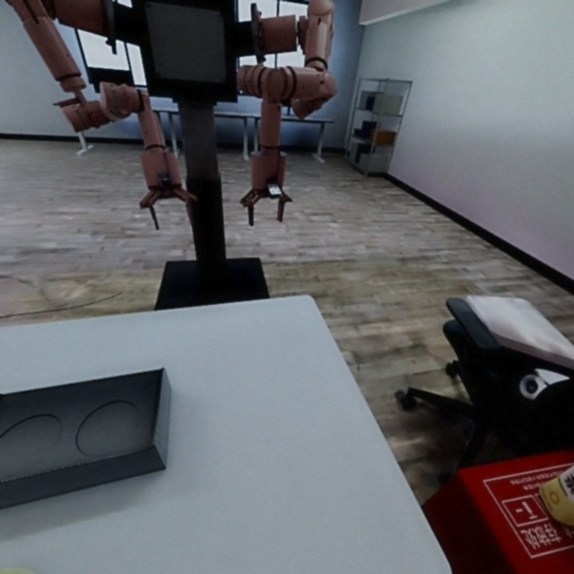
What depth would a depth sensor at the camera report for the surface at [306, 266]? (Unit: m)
2.354 meters.
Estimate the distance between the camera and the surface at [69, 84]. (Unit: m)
0.781 meters.
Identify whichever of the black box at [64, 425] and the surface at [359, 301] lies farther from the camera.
The surface at [359, 301].
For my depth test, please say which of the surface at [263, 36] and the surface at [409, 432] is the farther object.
The surface at [409, 432].
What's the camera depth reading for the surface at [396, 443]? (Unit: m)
1.229 meters.
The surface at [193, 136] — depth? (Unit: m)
1.019 meters.
